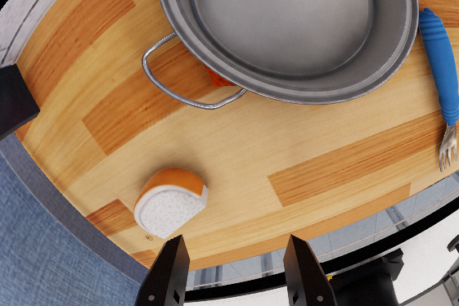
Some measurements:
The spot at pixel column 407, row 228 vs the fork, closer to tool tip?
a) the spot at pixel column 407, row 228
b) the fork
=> b) the fork
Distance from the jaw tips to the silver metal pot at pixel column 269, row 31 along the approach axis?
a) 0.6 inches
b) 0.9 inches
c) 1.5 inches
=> c) 1.5 inches
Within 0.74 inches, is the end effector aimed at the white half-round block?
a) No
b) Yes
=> a) No
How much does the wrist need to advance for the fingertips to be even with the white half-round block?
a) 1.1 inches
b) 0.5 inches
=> a) 1.1 inches
